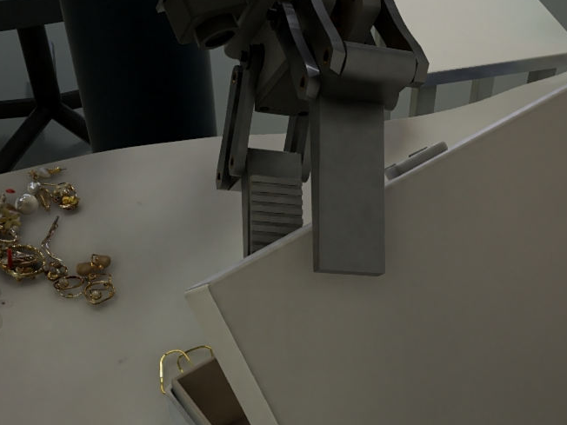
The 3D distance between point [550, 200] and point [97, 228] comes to 34.7 centimeters.
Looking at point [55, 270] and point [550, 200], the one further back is point [55, 270].
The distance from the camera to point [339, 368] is 31.3 centimeters.
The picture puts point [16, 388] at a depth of 51.1 centimeters.
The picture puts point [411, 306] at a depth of 32.9 centimeters.
